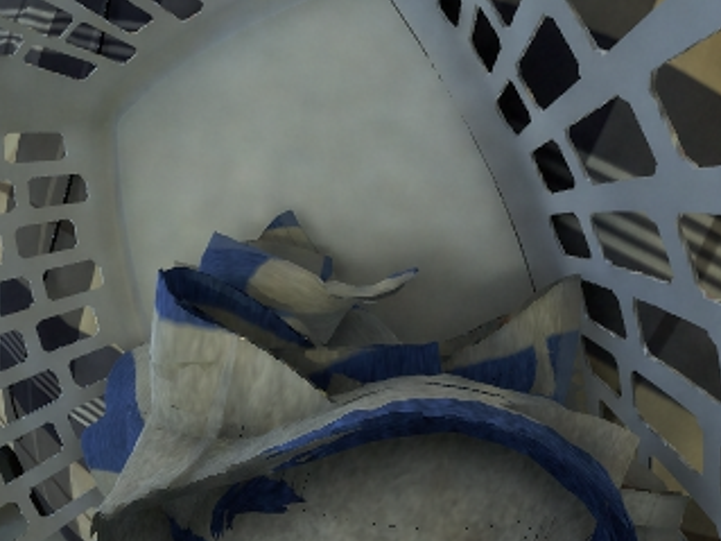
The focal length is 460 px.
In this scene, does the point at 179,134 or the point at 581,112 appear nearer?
the point at 581,112

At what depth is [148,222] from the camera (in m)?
0.322

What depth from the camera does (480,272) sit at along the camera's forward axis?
0.825 feet

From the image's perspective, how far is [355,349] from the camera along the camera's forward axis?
144 mm

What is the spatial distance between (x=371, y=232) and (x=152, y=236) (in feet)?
0.560

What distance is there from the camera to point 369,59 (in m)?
0.252

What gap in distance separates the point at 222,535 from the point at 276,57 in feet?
0.856

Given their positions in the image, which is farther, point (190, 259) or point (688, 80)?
point (190, 259)

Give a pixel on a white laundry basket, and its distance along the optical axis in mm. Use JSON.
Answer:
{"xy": [331, 48], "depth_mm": 259}

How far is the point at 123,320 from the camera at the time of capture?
1.085 feet

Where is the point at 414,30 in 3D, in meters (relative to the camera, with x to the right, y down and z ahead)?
(0.028, -0.138, 0.241)

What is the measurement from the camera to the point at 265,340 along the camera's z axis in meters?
0.157

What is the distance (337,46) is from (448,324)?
0.178m

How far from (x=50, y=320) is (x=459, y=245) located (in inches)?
14.66

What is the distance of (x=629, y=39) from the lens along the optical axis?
81 millimetres

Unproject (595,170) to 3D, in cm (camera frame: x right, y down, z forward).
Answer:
(11.5, -5.1, 20.6)

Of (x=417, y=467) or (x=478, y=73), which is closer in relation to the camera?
(x=417, y=467)

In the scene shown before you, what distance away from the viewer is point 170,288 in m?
0.136
